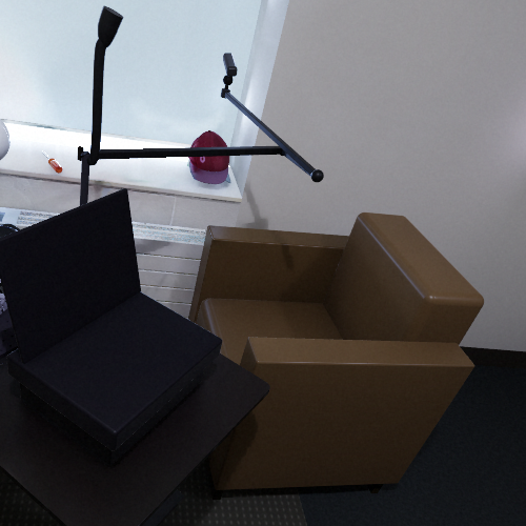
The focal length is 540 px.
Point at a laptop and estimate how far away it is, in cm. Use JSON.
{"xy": [68, 362], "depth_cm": 109.7}
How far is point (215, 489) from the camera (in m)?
1.880
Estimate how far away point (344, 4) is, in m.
1.760
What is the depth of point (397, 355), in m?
1.602
